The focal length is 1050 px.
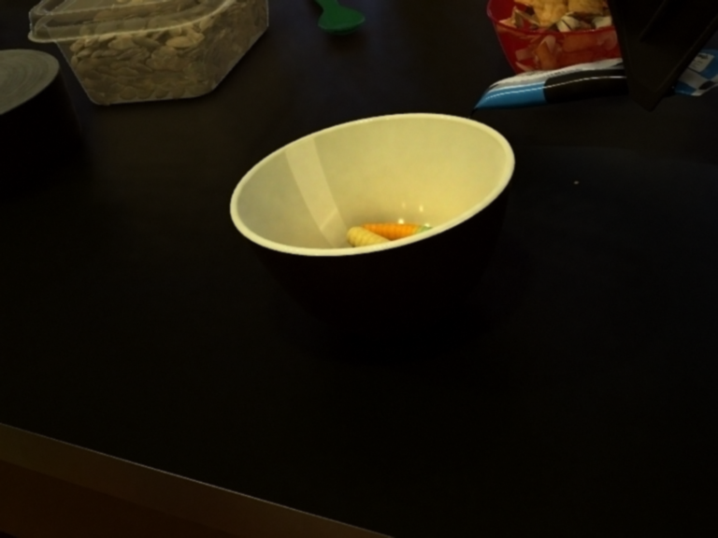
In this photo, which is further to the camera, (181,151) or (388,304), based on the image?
(181,151)

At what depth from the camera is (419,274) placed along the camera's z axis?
38.1cm

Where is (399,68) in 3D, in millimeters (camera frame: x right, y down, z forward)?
(27, -132, 687)

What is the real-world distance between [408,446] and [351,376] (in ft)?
0.17

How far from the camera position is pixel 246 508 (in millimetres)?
374

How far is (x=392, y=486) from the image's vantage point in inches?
14.17

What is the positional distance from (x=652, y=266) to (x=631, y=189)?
69 millimetres

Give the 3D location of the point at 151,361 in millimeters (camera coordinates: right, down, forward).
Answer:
(-90, 40, 452)

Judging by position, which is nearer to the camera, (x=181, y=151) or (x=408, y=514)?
(x=408, y=514)

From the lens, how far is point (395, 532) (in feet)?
1.12

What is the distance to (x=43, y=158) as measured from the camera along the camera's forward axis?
0.65m

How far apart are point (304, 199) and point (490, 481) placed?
16.3cm

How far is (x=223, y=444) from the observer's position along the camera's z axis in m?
0.40

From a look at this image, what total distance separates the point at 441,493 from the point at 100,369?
17.7 centimetres

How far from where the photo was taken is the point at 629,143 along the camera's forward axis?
538 millimetres

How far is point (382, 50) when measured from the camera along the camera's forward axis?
721mm

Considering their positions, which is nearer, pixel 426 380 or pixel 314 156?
pixel 426 380
